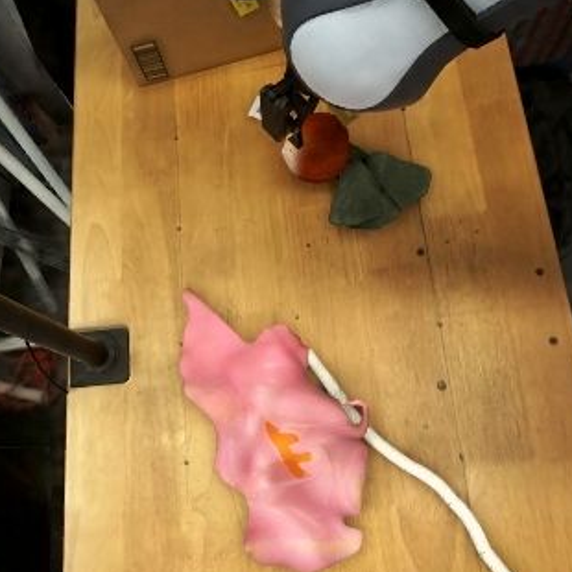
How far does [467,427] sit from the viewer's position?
1.980 feet

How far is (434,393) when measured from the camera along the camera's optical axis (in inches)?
24.26

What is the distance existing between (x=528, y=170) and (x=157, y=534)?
611mm

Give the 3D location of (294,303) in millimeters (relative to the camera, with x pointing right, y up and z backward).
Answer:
(8, -22, -659)

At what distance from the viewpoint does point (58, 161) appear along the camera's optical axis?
1774 millimetres

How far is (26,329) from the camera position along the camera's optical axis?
0.475 meters

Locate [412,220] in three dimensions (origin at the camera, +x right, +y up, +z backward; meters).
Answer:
(0.152, 0.079, -0.679)

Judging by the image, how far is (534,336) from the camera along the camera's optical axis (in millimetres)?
627

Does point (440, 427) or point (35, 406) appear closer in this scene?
point (440, 427)

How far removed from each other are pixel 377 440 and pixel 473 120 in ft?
1.365

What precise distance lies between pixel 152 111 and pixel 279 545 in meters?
0.581

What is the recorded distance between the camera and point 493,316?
0.637 m

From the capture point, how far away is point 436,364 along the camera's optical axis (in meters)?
0.626

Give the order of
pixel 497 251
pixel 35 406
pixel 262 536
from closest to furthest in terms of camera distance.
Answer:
pixel 262 536 < pixel 497 251 < pixel 35 406

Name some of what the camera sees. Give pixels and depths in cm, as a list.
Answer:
- vegetable plushie (323, 150): 64.0 cm
- pink cloth (288, 484): 55.7 cm

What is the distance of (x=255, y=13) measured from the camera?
2.283 feet

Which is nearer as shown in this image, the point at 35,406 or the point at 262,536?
the point at 262,536

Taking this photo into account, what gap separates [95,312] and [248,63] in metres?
0.405
